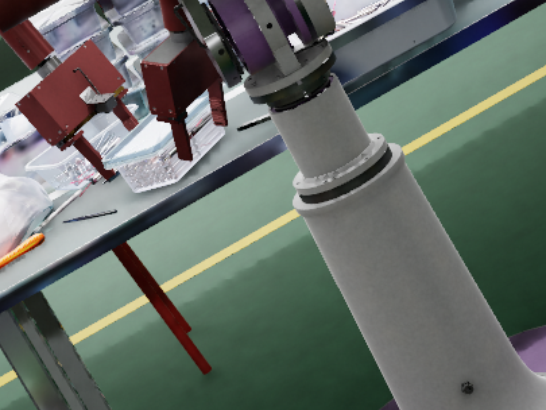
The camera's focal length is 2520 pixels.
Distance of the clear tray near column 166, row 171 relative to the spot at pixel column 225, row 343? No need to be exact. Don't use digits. One hundred sixty centimetres.
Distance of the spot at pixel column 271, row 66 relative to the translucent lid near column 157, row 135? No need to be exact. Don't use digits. Thirty-eight centimetres.
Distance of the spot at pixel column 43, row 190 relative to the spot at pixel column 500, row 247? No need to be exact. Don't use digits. One hundred thirty-three centimetres.
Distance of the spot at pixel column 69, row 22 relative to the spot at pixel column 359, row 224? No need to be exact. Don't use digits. Eighty-four centimetres.
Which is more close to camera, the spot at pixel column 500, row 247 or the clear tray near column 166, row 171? The clear tray near column 166, row 171.
